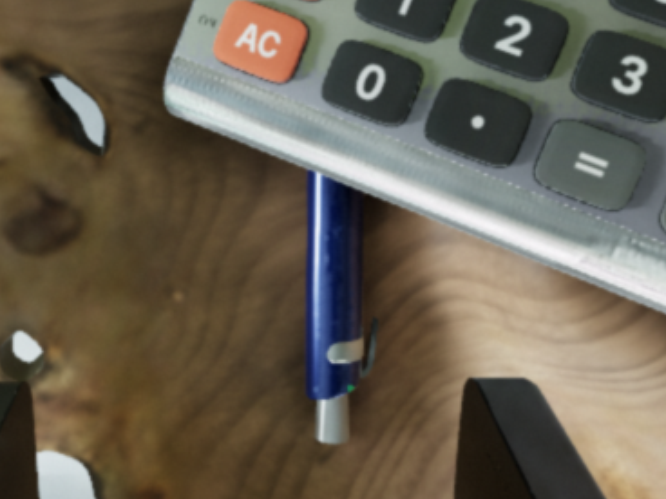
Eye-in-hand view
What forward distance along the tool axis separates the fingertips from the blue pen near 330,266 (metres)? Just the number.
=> 0.072
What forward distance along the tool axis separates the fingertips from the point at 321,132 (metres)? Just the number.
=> 0.057
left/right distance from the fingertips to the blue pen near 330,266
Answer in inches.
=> right: 0.6
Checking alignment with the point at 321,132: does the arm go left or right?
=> right
